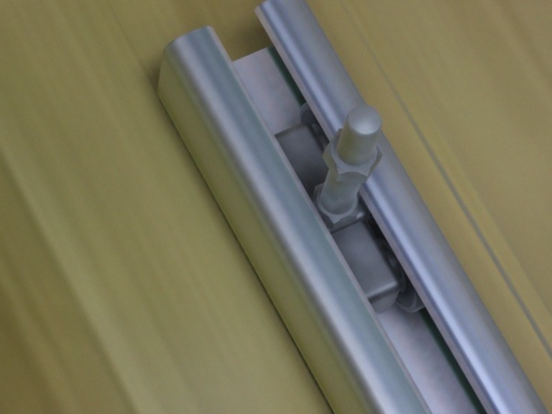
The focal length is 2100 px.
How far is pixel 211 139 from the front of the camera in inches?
27.13

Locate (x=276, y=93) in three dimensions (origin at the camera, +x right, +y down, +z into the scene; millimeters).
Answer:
(0, -40, 734)

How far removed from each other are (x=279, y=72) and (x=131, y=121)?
55mm

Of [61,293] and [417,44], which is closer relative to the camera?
[61,293]

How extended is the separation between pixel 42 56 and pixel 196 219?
0.264ft

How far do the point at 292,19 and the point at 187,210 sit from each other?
0.243 ft

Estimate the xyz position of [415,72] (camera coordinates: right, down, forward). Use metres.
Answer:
(0.049, -0.048, 0.745)

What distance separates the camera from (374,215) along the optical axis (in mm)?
681

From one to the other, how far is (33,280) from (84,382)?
0.039m

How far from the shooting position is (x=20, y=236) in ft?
2.309

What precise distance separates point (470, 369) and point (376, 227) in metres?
0.061

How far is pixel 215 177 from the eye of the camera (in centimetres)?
70.4

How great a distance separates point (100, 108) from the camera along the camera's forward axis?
72.6 centimetres

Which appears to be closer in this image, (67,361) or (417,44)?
(67,361)

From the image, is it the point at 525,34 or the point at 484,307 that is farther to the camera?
the point at 525,34

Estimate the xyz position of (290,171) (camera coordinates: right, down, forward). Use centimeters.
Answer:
(0.5, -1.2, 68.1)

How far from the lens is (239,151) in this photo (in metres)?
0.682

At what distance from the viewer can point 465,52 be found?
75.1 centimetres

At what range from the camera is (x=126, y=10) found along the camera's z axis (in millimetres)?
742

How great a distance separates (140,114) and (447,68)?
0.111m

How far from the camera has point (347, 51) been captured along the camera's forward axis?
746mm
